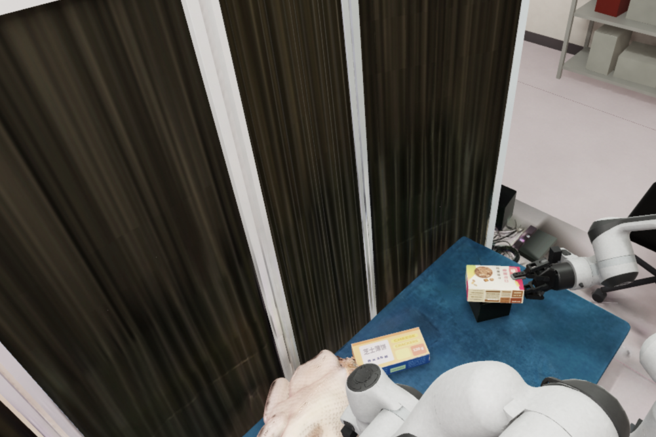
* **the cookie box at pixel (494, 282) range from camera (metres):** 1.40
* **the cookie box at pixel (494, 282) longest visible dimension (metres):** 0.15
